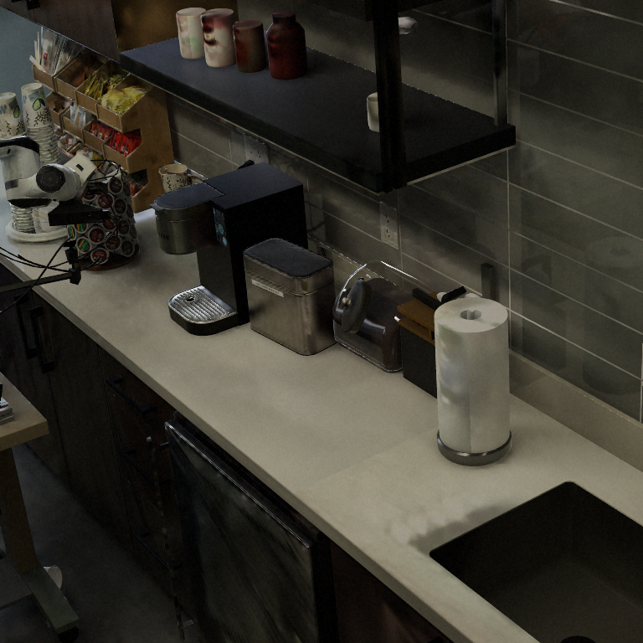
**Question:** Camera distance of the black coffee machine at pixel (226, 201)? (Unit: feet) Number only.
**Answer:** 11.3

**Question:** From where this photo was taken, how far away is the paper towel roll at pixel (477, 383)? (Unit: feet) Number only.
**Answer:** 9.3

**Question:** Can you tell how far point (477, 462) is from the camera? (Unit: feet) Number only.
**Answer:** 9.6

